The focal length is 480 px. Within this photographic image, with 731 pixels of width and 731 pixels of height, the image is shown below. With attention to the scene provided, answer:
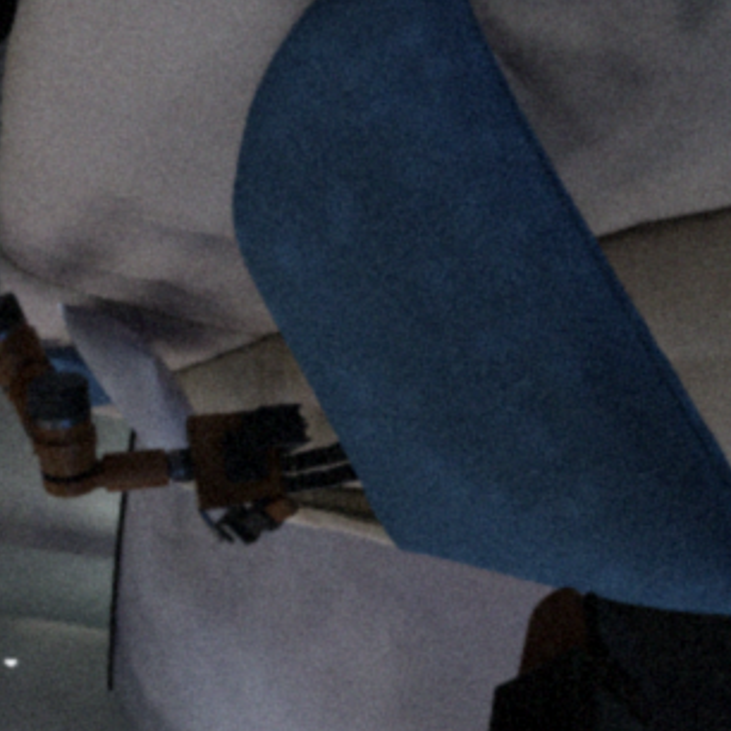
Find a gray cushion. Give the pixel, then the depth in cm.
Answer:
[130,390], 73.5 cm

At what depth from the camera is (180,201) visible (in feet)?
1.53

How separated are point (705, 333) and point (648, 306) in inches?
2.87

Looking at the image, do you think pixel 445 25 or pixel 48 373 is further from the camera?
pixel 48 373

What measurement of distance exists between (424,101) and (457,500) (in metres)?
0.18

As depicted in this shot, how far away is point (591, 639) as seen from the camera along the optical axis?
0.08m

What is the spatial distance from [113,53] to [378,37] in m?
0.22

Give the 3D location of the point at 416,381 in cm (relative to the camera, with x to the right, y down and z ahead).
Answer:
(2.2, 0.6, 19.9)

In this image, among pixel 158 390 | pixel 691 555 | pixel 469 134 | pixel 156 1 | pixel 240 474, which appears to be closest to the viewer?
pixel 691 555

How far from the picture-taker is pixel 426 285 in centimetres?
18.8

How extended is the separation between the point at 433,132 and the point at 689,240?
40.2cm

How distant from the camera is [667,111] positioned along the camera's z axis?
0.27 m

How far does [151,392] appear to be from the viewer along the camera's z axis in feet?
2.34

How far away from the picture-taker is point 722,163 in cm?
30.9

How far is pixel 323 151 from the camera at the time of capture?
0.21 m

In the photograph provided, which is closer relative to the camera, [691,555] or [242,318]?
[691,555]

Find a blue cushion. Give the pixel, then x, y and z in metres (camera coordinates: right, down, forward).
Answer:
[397, 235], at (0.014, -0.054, 0.193)

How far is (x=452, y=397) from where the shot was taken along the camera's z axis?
0.618 feet

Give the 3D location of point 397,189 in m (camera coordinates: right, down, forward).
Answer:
(0.014, -0.073, 0.189)
